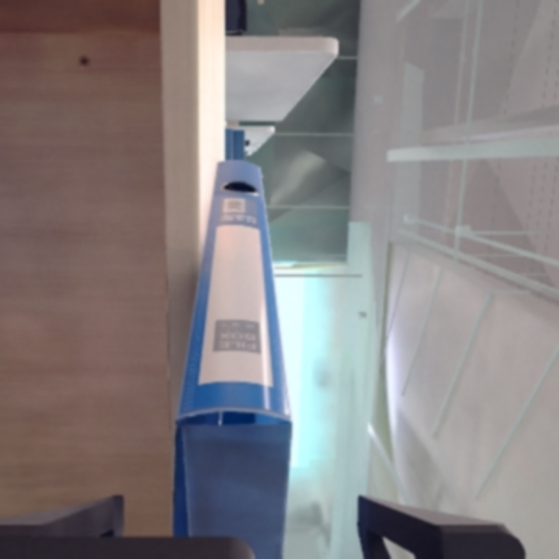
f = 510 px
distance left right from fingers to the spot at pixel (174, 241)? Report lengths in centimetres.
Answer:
From here, 3.4 centimetres left.
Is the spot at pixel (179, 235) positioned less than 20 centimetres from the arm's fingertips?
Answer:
yes
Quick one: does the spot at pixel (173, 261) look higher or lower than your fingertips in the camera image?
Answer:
In the camera image, the spot at pixel (173, 261) appears higher than the fingertips.
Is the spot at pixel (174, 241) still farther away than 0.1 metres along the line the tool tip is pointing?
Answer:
no
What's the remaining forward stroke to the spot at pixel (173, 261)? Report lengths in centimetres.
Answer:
The spot at pixel (173, 261): 7.4 centimetres.
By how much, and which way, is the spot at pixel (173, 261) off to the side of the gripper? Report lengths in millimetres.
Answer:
My estimate is 35 millimetres left.
